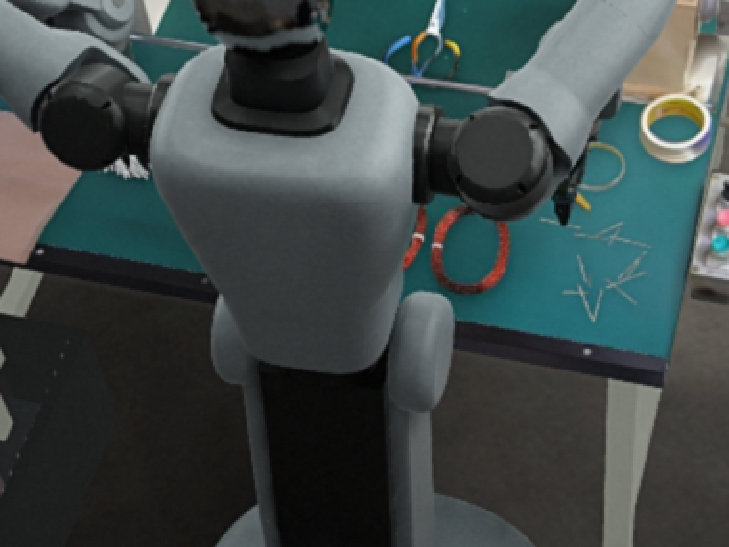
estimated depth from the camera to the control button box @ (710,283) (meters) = 2.46
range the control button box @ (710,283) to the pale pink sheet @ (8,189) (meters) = 0.99
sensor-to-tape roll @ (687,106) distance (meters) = 2.62
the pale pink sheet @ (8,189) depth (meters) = 2.66
